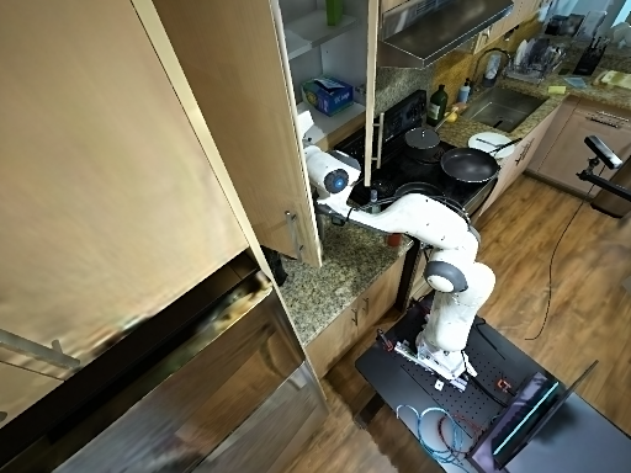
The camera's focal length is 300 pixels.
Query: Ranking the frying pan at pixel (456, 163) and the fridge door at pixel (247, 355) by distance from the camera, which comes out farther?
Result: the frying pan
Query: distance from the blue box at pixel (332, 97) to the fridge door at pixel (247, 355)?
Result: approx. 99.7cm
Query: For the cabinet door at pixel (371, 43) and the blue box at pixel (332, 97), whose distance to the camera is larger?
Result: the blue box
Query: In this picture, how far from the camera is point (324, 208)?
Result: approx. 85.7cm
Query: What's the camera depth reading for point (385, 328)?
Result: approx. 227.8cm
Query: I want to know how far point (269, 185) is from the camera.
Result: approx. 69.5cm
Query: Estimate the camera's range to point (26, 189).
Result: approx. 32.0cm
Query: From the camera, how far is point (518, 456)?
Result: approx. 103.7cm
